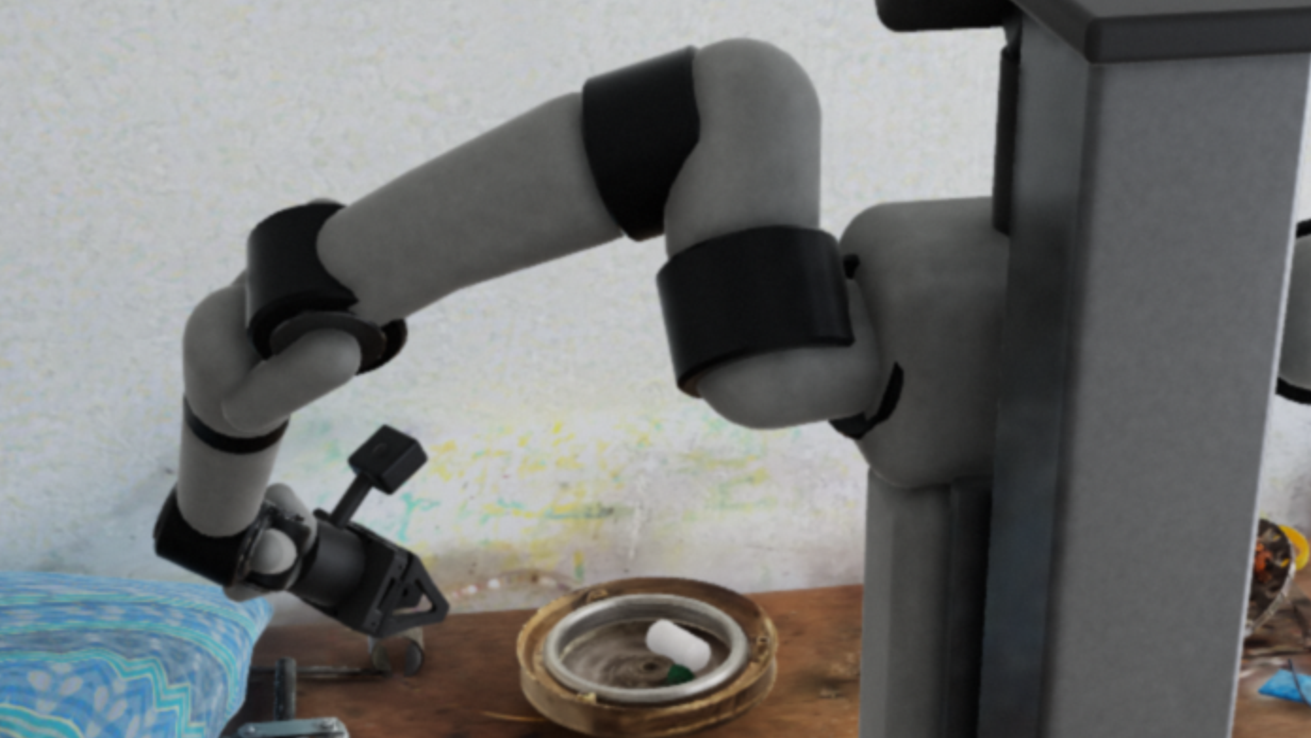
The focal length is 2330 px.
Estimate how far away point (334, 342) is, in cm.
127.3
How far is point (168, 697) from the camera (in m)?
1.777
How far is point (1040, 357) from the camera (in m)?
1.069
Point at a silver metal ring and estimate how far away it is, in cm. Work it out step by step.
Location: (727, 676)
Edge pixels: (541, 652), (746, 652)
Apparent span = 746 − 541 = 205 px
Actual span ≈ 16.6 cm
Distance from the camera = focal length × actual span / apparent span = 2330 × 16.6 / 205 = 188.7 cm
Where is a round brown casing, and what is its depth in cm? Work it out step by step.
Location: (747, 699)
Edge pixels: (518, 658), (774, 658)
Apparent span = 774 − 518 = 256 px
Actual span ≈ 20.8 cm
Distance from the camera = focal length × actual span / apparent span = 2330 × 20.8 / 256 = 189.3 cm
